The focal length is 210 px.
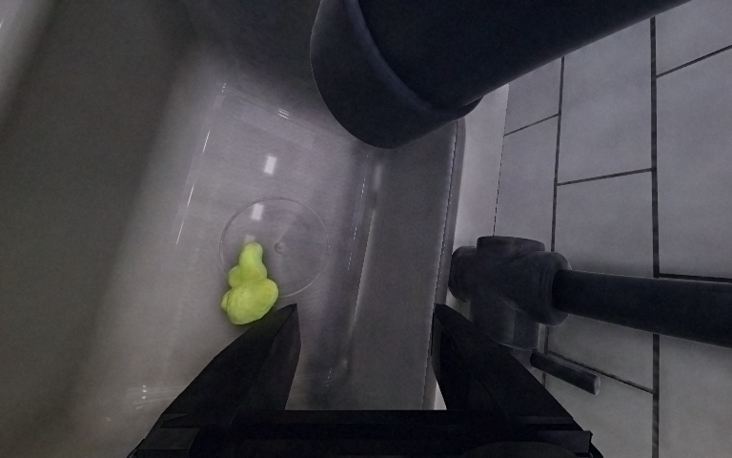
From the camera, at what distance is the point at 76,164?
0.073 metres

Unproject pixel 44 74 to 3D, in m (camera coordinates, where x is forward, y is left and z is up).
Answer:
(0.060, 0.090, 0.043)

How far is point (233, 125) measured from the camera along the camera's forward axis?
0.132m

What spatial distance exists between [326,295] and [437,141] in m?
0.133

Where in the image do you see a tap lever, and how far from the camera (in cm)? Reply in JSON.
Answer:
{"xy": [577, 379], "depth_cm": 8.7}

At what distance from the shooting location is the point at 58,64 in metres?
0.063

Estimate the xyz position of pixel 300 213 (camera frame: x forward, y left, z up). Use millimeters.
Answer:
(150, 46, 11)

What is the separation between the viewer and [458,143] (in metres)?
0.133

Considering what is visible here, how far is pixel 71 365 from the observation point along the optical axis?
0.282 feet

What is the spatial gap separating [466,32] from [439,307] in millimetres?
87

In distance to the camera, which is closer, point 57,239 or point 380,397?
point 57,239

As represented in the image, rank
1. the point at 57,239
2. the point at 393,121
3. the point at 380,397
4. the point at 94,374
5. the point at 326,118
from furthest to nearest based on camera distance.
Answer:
the point at 326,118, the point at 380,397, the point at 94,374, the point at 57,239, the point at 393,121

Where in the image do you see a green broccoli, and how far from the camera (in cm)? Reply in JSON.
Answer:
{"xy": [241, 306], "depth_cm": 11.2}

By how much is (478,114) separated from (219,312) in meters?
0.216

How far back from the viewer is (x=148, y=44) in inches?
3.52

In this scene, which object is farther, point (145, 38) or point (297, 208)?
point (297, 208)

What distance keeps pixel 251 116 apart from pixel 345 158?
0.220 feet

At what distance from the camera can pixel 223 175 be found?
128 mm

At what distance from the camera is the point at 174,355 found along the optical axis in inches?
4.56
